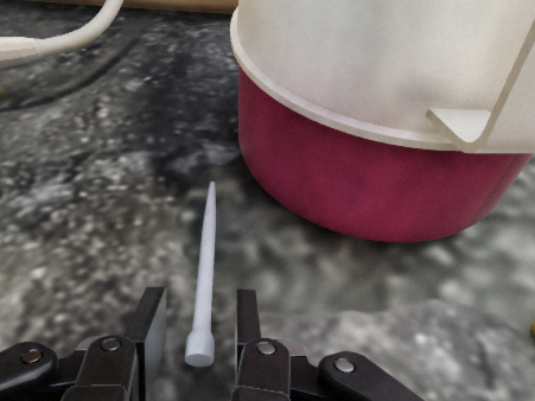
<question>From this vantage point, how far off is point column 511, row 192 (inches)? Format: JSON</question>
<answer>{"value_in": 8.6}</answer>
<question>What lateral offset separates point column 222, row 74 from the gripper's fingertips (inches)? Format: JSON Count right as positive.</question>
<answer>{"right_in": 0.1}</answer>
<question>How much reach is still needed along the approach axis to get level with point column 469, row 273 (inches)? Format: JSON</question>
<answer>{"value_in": 1.2}</answer>
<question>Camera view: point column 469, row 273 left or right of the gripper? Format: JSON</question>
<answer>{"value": "right"}</answer>
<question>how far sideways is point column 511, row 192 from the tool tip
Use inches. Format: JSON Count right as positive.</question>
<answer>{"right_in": 5.8}</answer>
